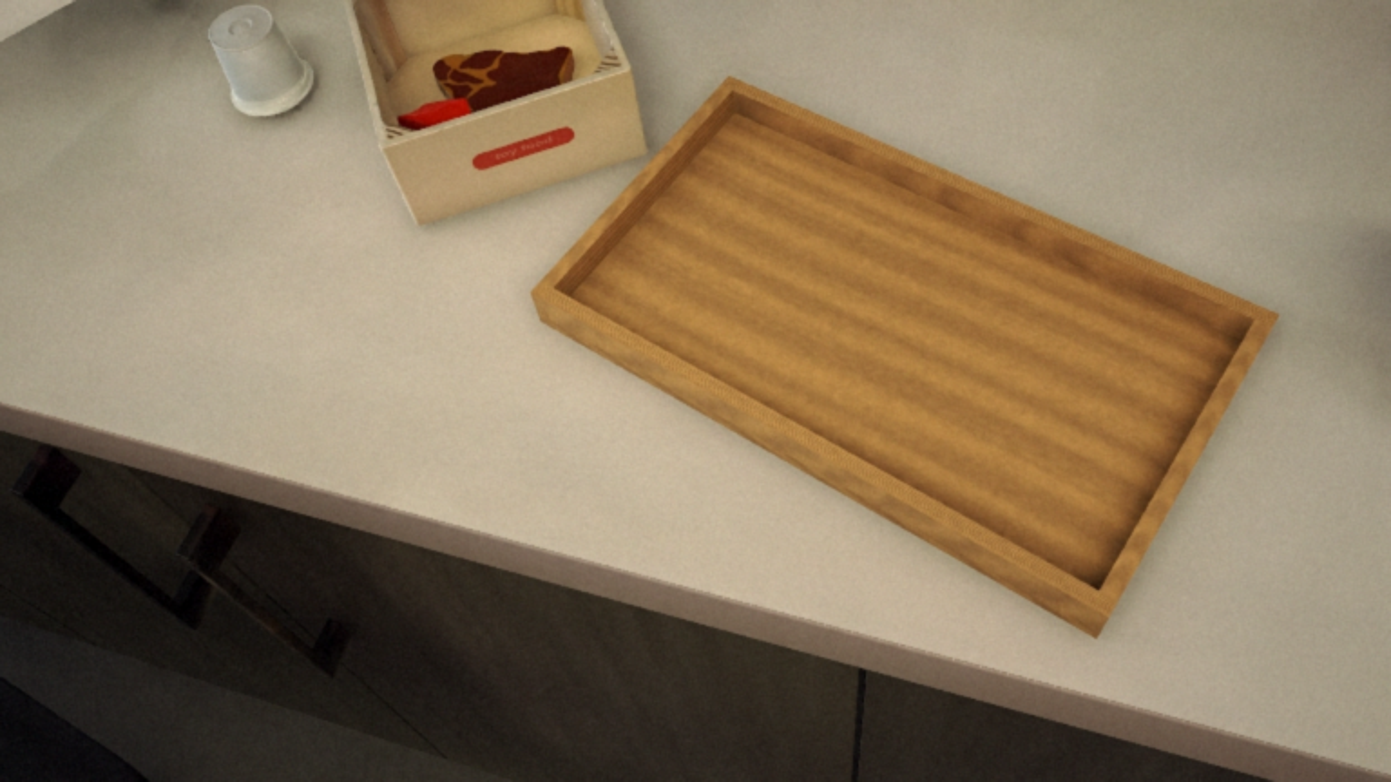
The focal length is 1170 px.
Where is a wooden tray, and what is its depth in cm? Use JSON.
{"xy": [846, 469], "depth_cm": 50.3}
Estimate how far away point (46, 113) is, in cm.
70.9
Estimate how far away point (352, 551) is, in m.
0.68
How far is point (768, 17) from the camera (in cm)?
69.1
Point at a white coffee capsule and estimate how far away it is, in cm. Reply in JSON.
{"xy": [279, 71], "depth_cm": 66.8}
